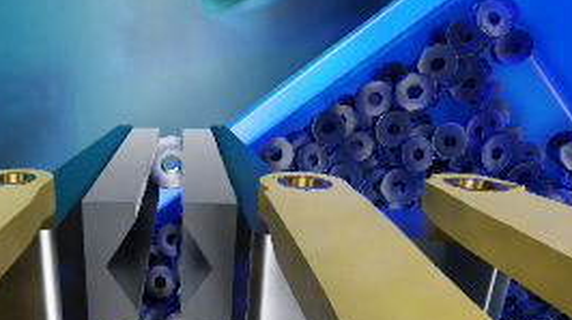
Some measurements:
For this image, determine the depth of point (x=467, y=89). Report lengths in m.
Around 0.218 meters.
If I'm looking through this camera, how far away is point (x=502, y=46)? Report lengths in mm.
Around 229 millimeters.
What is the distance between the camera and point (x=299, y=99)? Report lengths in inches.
Around 6.8 inches.
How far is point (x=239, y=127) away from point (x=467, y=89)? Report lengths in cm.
Around 10.1 centimeters.
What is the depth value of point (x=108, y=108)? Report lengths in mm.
Around 194 millimeters.
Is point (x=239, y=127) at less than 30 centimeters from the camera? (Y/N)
Y.
